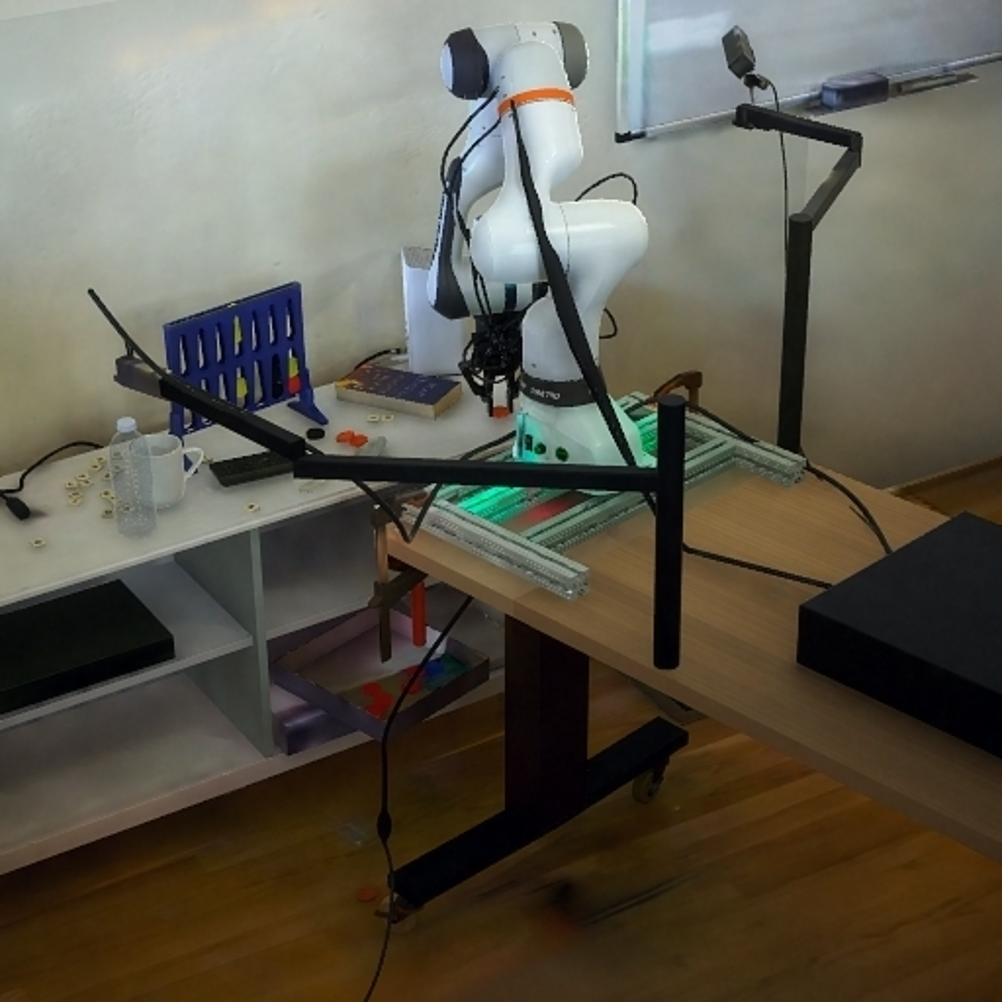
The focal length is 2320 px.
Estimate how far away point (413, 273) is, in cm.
395.6
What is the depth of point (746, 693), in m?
2.951
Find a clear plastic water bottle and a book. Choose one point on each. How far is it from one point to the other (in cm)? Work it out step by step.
Clear plastic water bottle: at (137, 515), depth: about 355.2 cm
Book: at (368, 380), depth: about 398.9 cm
Gap in the image plane: about 40.1 cm
Depth gap = 398.9 - 355.2 = 43.7 cm
Total distance = sqrt(gap in the image plane^2 + depth gap^2) = sqrt(40.1^2 + 43.7^2) = 59.3 cm
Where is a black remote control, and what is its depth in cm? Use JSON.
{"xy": [255, 468], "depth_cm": 371.6}
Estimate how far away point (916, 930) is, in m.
3.673
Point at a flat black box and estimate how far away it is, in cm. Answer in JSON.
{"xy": [128, 629], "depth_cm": 371.8}
